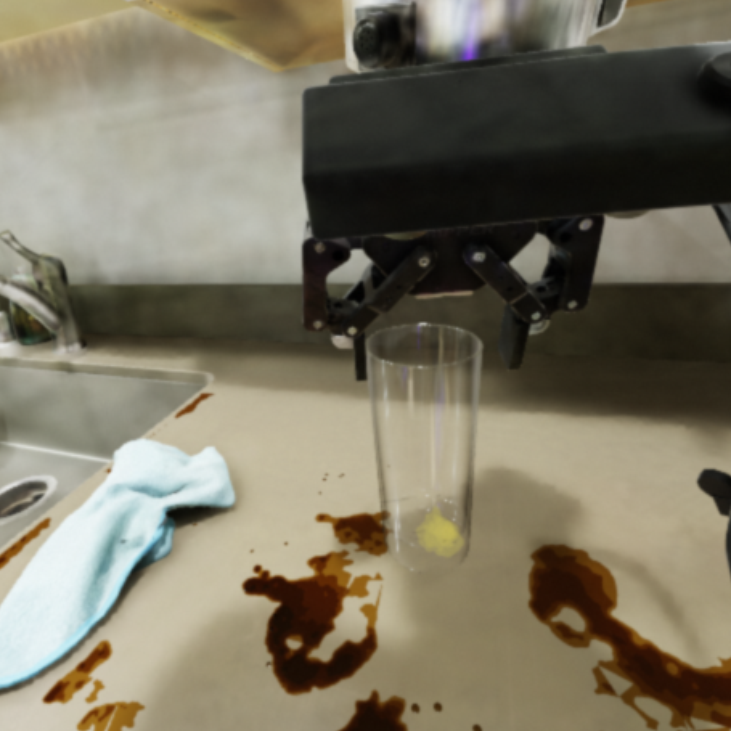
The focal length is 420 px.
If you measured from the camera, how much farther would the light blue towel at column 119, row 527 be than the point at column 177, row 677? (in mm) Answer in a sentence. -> The light blue towel at column 119, row 527 is 59 mm farther back.
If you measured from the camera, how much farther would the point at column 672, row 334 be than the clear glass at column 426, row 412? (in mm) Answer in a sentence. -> The point at column 672, row 334 is 339 mm farther back.
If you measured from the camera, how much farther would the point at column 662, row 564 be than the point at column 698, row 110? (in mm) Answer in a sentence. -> The point at column 662, row 564 is 237 mm farther back.
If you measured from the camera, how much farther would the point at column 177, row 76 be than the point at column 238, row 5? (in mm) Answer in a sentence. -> The point at column 177, row 76 is 255 mm farther back.
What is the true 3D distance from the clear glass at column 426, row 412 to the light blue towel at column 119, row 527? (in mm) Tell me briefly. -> Somewhere around 248 mm.
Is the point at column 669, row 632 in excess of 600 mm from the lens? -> no
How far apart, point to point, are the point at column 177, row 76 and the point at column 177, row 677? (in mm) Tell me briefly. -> Estimated: 760 mm.
